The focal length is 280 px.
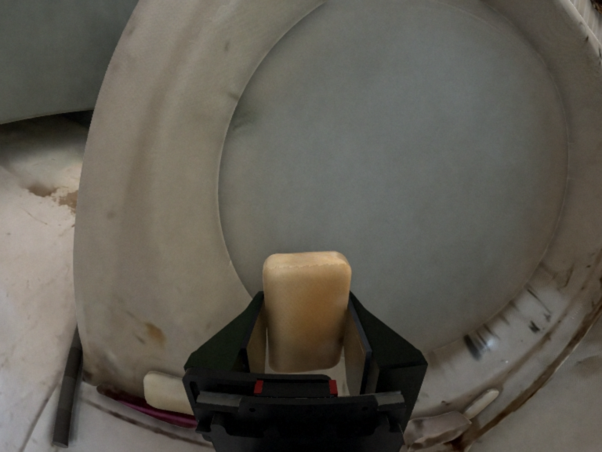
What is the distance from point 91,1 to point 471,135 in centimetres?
91.3

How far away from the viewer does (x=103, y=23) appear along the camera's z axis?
1.679 ft

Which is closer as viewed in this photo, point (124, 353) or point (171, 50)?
point (171, 50)

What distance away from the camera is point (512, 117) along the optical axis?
0.661 ft

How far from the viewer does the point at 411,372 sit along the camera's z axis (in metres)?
0.099

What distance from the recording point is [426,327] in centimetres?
29.9

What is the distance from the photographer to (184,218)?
0.593 ft

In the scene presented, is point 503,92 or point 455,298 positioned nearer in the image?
point 503,92

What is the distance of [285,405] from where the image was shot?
82mm

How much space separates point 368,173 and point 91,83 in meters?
0.898

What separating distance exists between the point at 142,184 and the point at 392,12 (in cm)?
21.9

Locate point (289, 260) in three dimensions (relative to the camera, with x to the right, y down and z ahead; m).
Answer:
(-0.006, 0.019, 0.147)

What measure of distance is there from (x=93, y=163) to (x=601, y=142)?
464 mm

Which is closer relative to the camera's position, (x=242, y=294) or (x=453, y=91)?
(x=453, y=91)

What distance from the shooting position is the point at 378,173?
21.9 cm

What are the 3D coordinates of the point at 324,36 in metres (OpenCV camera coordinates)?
(0.017, -0.141, 0.172)

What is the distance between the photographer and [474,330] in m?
0.313
